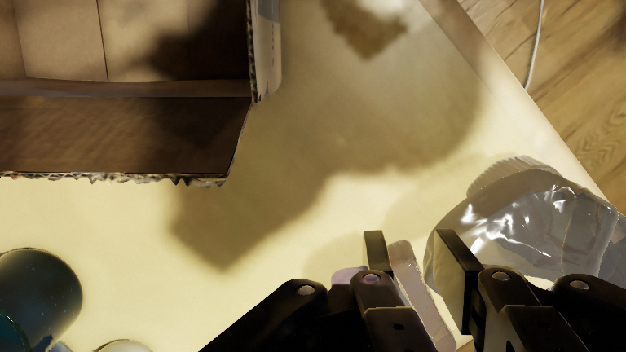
Prompt: Give me the range from the camera to point (94, 101). Answer in cm. Tell me briefly.
Response: Relative to the camera, point (94, 101) sits at a depth of 24.5cm.

Prompt: Give me the depth of point (358, 303). Answer in cm. Tell me briefly.
Response: Seen from the camera, point (358, 303) lies at a depth of 11.2cm.

Prompt: Does the gap between the lens and point (553, 36) exceed 50cm? (Y/N)
Response: Y.

Prompt: Camera distance of point (317, 15) in cm? Tell me briefly.
Response: Measured from the camera, point (317, 15) is 36.8cm away.

Prompt: How far does point (384, 124) lie from the point of view of this shot in cm? Tell me briefly.
Response: Looking through the camera, point (384, 124) is about 39.1cm away.

Prompt: Which is closest to the camera between point (410, 71) and point (154, 297)? Tell me briefly.
Response: Between point (154, 297) and point (410, 71), the nearer to the camera turns out to be point (410, 71).

